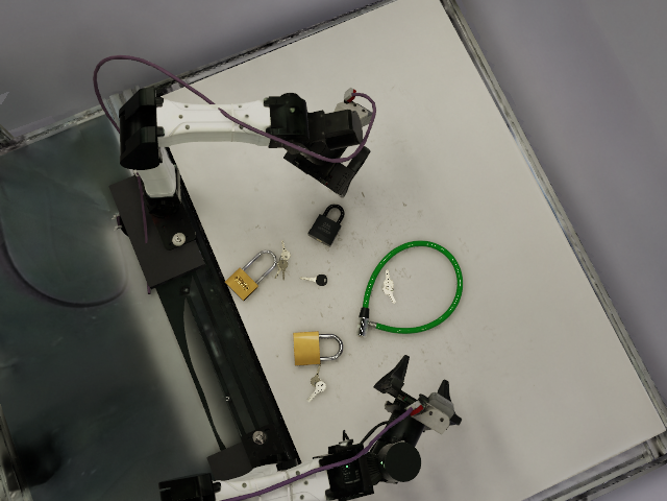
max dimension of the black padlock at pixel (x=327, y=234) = 0.09 m
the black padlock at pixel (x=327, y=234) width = 0.06 m
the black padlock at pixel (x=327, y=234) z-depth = 1.58 m
